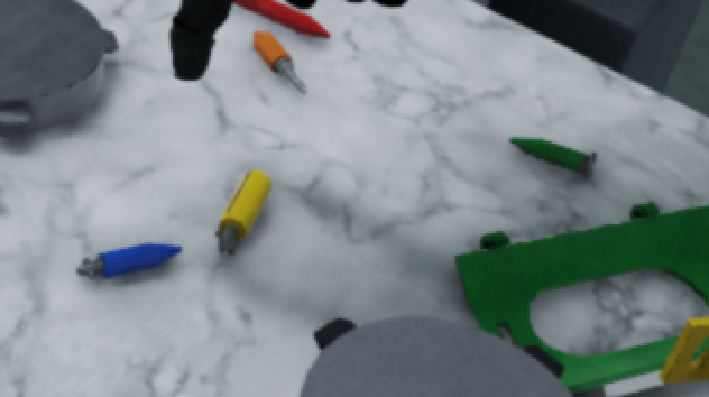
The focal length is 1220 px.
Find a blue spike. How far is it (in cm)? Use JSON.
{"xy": [146, 261], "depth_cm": 62.6}
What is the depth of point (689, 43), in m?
2.416
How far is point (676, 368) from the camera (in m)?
0.456
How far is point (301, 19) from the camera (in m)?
0.832
